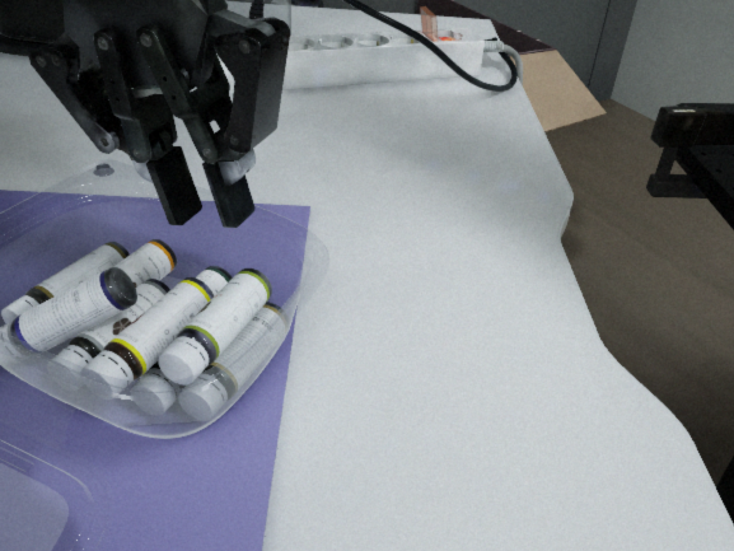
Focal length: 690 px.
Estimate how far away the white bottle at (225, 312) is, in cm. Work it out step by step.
Actual span ≈ 2.3 cm
Edge pixels: (212, 299), (242, 329)
Apparent span = √((242 - 212)² + (329 - 299)²) = 42 px
Depth = focal length × actual span / apparent span = 690 × 2.3 / 42 = 37.8 cm
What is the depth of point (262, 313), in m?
0.40
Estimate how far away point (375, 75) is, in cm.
75.8
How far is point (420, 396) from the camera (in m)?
0.40
